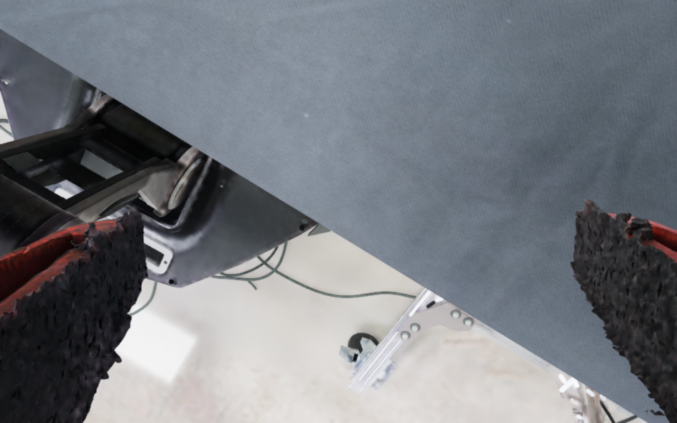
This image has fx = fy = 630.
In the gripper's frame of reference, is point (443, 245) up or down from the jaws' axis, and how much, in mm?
61 millimeters down
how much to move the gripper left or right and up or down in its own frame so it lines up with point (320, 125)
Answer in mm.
10 millimeters left and 11 millimeters down
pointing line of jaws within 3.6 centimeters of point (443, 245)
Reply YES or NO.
NO
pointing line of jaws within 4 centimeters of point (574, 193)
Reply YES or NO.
NO
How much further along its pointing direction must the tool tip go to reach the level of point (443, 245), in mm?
147 millimeters
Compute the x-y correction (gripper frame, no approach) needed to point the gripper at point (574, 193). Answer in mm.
85 millimeters right and 33 millimeters down
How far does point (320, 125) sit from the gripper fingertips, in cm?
15.1 centimeters
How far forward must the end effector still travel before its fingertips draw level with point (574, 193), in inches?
5.2 inches
